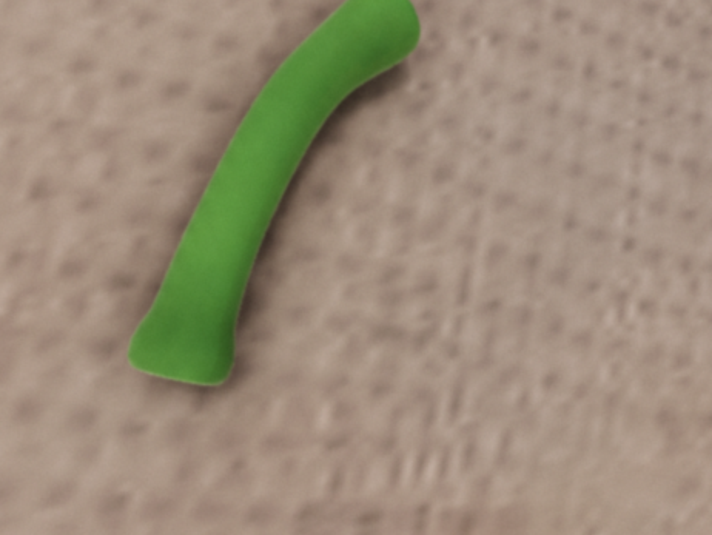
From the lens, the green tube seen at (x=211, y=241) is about 7.9 centimeters away.
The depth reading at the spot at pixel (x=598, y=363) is 10.9 centimeters.
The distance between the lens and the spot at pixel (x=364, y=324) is 9.7 centimeters.
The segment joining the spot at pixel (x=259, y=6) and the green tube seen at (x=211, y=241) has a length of 5.1 centimeters.
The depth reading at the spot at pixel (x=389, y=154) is 10.1 centimeters.
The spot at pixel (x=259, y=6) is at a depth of 9.6 centimeters.
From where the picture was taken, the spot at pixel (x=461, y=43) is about 10.6 centimeters away.
